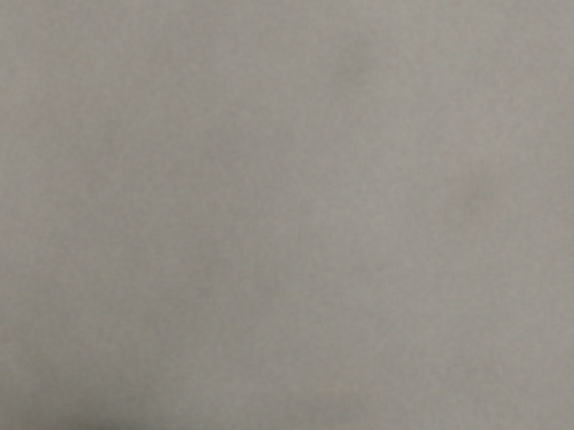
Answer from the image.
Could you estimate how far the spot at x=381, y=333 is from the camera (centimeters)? about 15.4 centimeters
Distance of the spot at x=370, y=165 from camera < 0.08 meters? no
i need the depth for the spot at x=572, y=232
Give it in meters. about 0.153 meters
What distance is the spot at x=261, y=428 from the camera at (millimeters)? about 158 millimeters
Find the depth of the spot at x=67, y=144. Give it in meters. about 0.135 meters
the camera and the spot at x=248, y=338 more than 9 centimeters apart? yes
